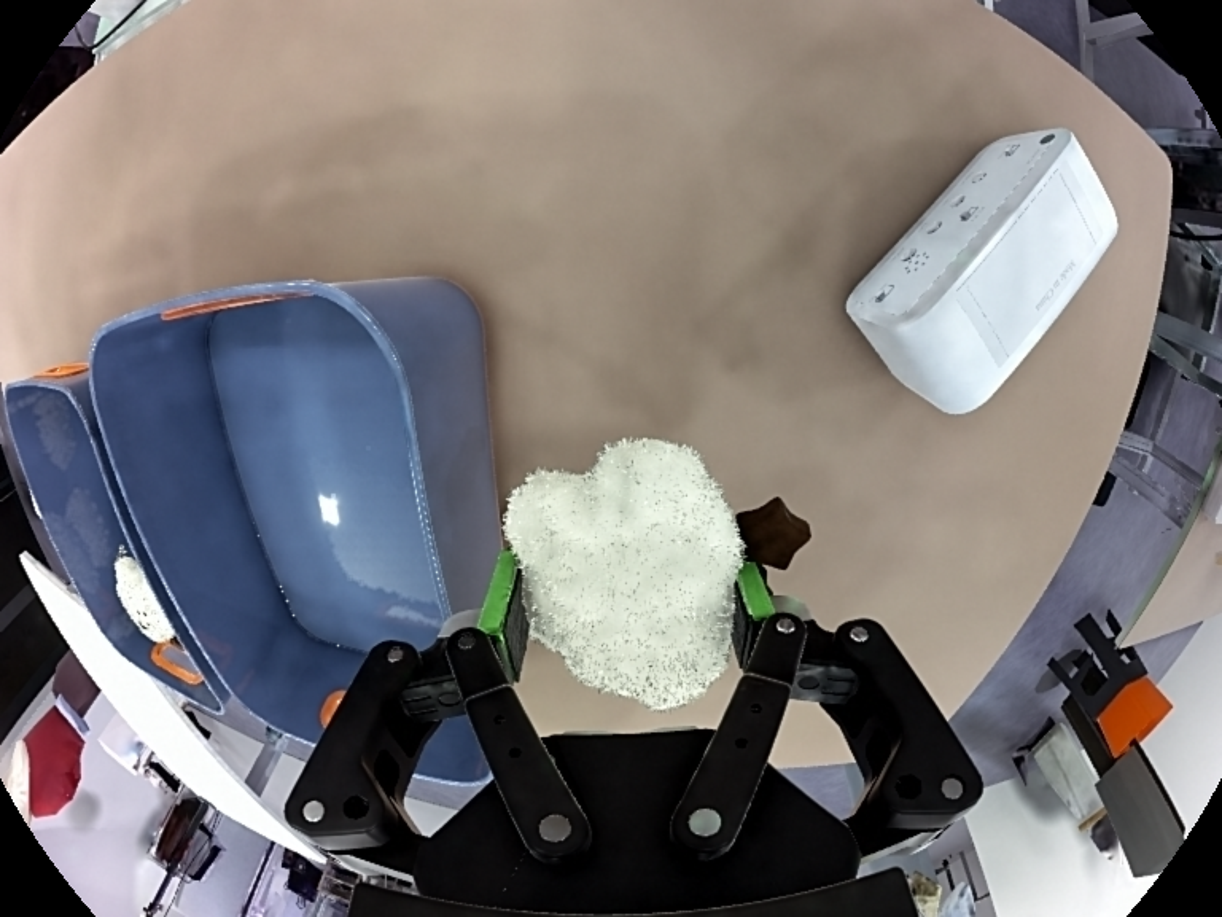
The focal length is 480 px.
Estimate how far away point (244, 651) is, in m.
0.242
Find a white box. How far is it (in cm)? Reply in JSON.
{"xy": [945, 301], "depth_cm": 12.6}
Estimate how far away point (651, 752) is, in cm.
8.3
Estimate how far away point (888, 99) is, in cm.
14.6
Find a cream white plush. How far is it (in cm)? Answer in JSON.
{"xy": [665, 585], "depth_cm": 11.8}
